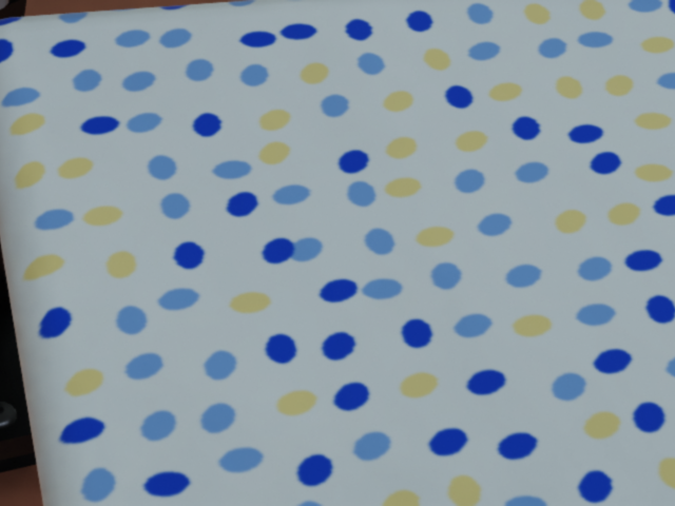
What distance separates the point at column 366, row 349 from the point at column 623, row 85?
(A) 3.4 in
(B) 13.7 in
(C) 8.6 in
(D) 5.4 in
(D)
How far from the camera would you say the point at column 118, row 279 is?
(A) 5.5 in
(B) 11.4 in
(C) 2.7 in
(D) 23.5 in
(D)
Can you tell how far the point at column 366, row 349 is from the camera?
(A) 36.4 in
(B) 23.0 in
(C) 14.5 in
(B)
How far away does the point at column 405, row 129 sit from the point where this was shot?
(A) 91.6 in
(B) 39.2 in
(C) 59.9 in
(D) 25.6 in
(D)
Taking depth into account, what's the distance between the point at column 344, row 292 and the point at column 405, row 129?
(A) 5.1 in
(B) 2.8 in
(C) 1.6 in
(B)
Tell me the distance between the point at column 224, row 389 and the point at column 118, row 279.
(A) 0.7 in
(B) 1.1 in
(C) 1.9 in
(C)
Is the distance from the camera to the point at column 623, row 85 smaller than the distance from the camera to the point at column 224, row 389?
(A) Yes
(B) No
(B)
